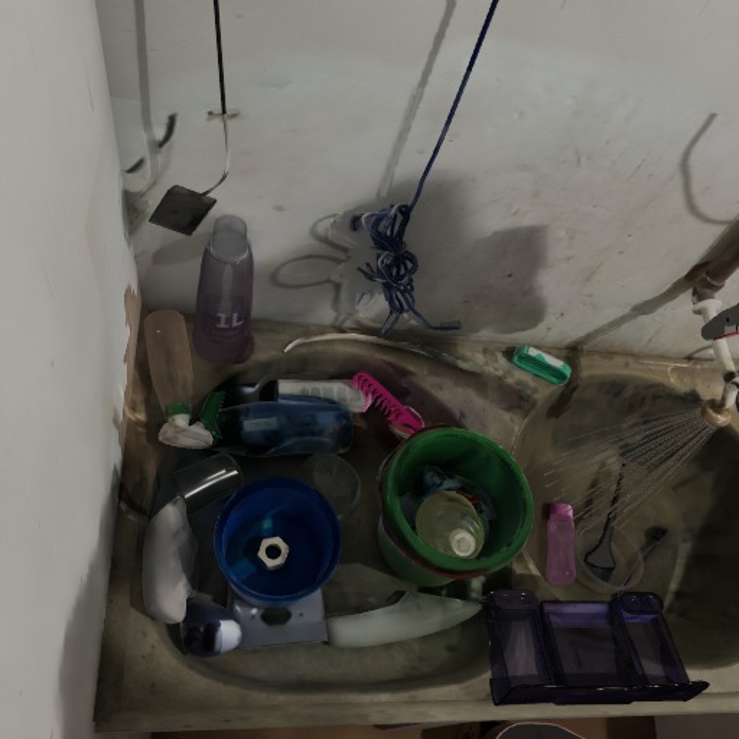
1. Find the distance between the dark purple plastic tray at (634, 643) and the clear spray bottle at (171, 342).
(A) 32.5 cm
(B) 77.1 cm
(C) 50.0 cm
(B) 77.1 cm
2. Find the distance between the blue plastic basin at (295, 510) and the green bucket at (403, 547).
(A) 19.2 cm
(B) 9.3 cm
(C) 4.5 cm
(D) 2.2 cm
(A) 19.2 cm
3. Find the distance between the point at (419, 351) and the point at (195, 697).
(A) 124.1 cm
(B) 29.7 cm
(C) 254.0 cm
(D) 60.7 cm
(D) 60.7 cm
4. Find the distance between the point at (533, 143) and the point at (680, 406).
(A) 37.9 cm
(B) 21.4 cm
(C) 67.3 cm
(C) 67.3 cm
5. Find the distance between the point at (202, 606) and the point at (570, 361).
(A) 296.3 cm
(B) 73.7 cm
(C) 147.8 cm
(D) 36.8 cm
(B) 73.7 cm
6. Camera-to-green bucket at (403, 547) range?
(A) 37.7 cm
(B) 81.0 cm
(B) 81.0 cm
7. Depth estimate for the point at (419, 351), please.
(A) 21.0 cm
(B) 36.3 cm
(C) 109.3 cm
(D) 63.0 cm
(C) 109.3 cm
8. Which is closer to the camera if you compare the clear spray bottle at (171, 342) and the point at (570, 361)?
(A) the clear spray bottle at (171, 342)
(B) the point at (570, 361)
(A) the clear spray bottle at (171, 342)
